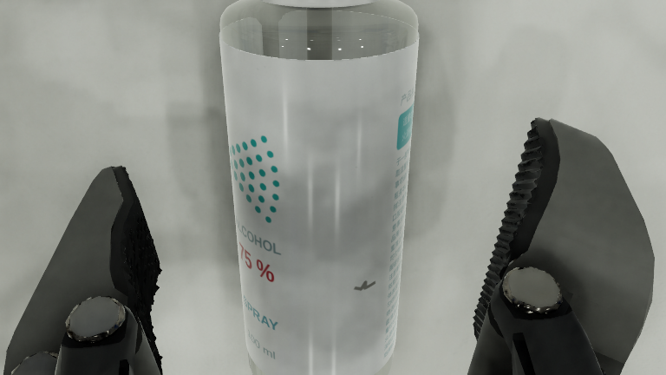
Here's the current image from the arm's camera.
Q: Under 0.023 m from my fingertips to the point at (439, 82)?
A: No
Q: how much left or right till im lined up with the point at (47, 4)
A: Left 0.062 m
Q: For this frame, decide whether the end effector is aligned with the point at (506, 153) to within 0.02 m.
A: No
Q: how far ahead of the gripper tips is the point at (47, 4) along its axis
A: 0.024 m
